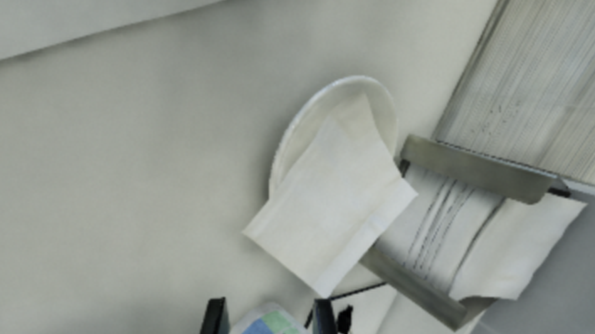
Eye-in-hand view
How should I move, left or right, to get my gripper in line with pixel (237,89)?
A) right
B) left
B)
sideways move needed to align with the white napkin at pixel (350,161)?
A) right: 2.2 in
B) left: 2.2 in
A)
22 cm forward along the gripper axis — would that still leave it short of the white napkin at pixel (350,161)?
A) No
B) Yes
A)
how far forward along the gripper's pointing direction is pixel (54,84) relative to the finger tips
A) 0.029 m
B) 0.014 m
A)
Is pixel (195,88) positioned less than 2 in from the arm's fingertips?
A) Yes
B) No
B)
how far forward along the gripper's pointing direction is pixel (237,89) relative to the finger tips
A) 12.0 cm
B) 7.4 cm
B)
